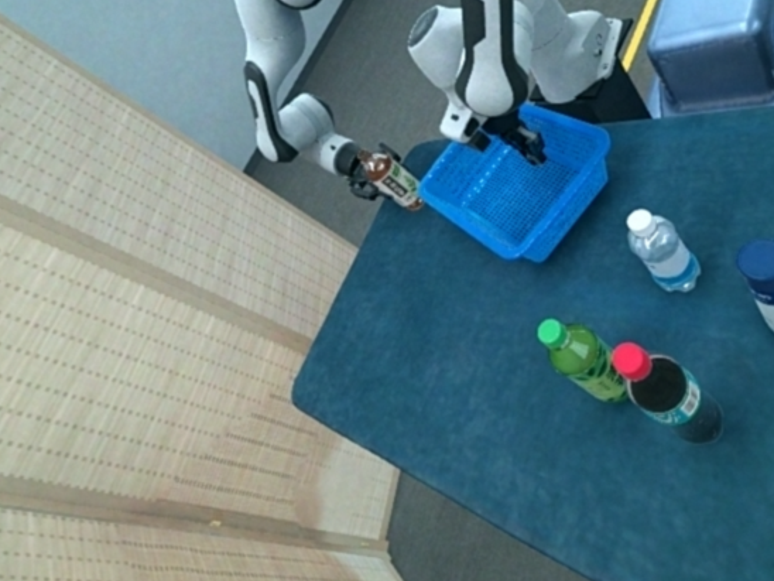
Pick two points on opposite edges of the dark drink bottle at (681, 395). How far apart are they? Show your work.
Actual span: about 5.8 cm
Edge pixels: (656, 421), (696, 381)
Span in pixels = sqrt((696 - 656)^2 + (421 - 381)^2) = 57 px
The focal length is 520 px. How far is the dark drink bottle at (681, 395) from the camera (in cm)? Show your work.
Depth = focal length * actual span / span in pixels = 520 * 5.8 / 57 = 52.9 cm
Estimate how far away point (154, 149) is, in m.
1.51
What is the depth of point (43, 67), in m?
1.34
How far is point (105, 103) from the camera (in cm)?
145.0
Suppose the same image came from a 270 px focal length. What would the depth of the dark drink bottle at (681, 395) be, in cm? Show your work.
Depth = focal length * actual span / span in pixels = 270 * 5.8 / 57 = 27.5 cm
